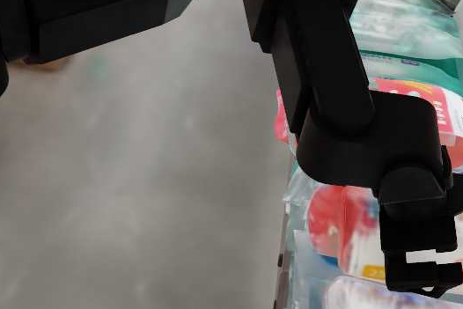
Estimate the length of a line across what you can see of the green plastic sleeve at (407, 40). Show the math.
True size ≈ 6.5 cm
Edge pixels: (405, 56), (411, 21)
Size in the image = √((411 - 405)² + (56 - 21)²) = 36 px
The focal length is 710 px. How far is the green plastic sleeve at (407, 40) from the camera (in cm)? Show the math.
Distance from the camera = focal length × true size / size in the image = 710 × 6.5 / 36 = 128.2 cm
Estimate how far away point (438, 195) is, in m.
0.576
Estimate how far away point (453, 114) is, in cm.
84.4
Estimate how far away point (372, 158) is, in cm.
55.3
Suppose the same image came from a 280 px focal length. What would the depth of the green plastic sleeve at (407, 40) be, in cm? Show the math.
Distance from the camera = focal length × true size / size in the image = 280 × 6.5 / 36 = 50.6 cm
